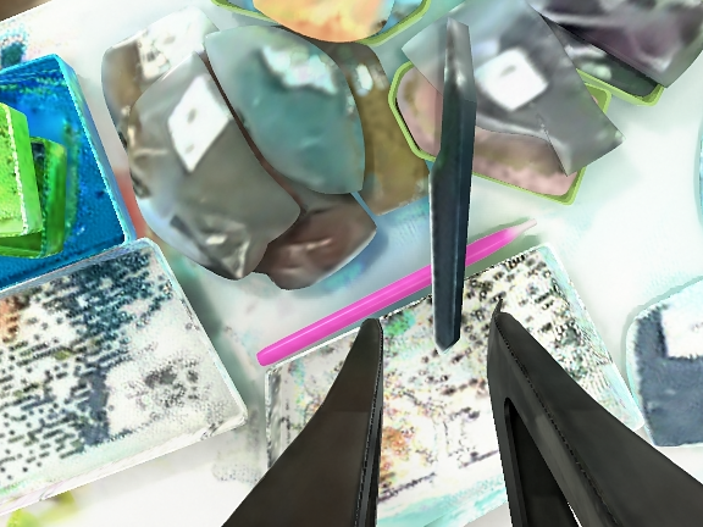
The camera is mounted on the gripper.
Question: What is the distance between the camera and the black tweezers at <449, 270>? I need it in millimeters.
Answer: 151 millimeters

Question: how far away is the spot at pixel <701, 90> from the camera in this shot
I need it in millimeters.
Answer: 154 millimeters

Question: What distance is the grey-brown packet at <223, 234> from the camera at? I need it in millimeters.
Answer: 170 millimeters

Question: Please tell me the depth of the muted teal packet at <298, 114> as seen from the camera. I need it in millimeters.
Answer: 162 millimeters

